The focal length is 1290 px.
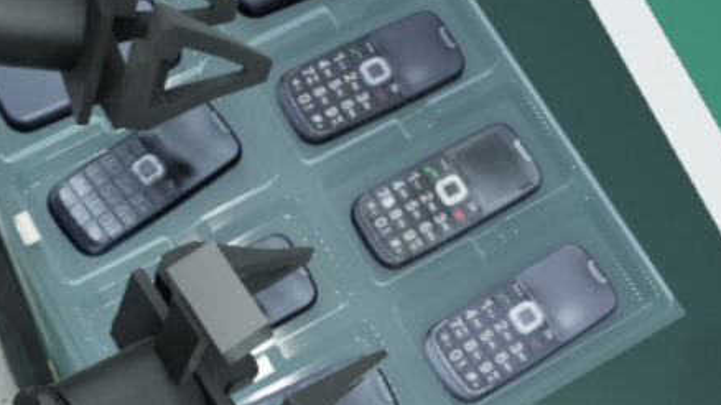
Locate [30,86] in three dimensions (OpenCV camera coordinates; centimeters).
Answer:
(-20.6, -7.2, 81.9)

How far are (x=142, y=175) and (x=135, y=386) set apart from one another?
25.5 centimetres

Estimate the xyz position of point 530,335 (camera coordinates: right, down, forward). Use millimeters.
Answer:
(102, 79, 769)

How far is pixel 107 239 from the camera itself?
78.4 centimetres

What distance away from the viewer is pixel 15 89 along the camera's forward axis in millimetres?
818

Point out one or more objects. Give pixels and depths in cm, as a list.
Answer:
- black keypad phone [400,234]: 79.0 cm

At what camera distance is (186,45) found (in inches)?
26.03

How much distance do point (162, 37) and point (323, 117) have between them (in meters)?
0.188

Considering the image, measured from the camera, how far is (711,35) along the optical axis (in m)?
0.869

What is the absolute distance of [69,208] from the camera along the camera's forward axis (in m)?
0.791

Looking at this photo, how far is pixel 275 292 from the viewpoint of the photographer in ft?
2.545

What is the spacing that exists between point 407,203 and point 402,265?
39mm

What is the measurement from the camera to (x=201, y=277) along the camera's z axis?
522mm

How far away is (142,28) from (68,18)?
9.0 cm

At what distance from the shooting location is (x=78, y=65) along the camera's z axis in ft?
2.206
